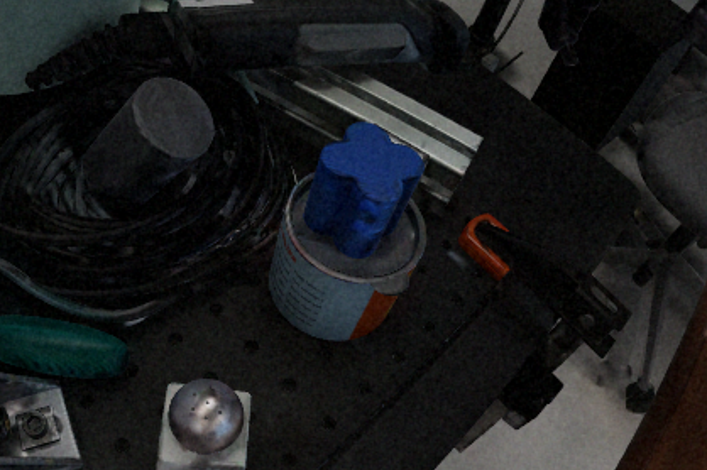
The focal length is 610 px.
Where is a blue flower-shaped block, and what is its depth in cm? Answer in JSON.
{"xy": [350, 208], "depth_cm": 24.1}
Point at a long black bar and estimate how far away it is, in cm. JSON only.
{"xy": [427, 41], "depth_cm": 37.2}
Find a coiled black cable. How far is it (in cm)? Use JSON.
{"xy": [31, 237], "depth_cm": 24.0}
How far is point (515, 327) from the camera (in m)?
0.33
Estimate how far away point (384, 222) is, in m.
0.24
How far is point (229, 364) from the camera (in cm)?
27.1
